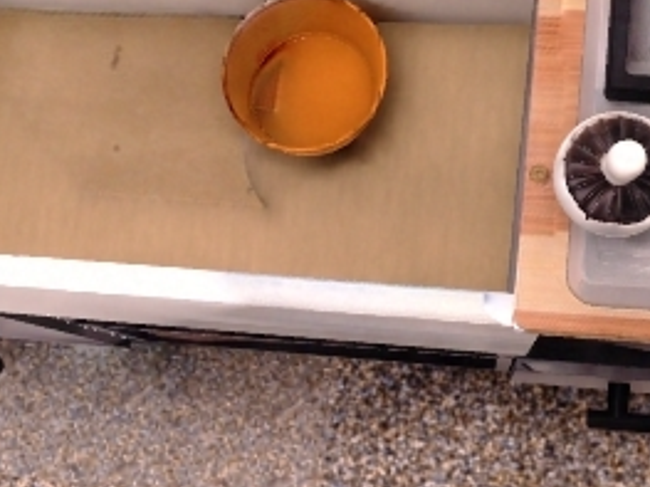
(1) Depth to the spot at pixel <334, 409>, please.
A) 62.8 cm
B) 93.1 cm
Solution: B)
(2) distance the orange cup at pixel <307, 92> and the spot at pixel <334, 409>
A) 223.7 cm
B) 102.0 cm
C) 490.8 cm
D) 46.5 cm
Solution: D)
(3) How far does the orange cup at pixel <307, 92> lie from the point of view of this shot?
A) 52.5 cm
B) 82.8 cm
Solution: A)
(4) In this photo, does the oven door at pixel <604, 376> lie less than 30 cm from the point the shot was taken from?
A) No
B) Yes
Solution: A)
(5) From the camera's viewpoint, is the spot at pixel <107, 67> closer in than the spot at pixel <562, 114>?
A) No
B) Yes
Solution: A)
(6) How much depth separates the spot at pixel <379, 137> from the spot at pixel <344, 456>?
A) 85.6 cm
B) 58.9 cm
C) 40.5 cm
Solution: C)
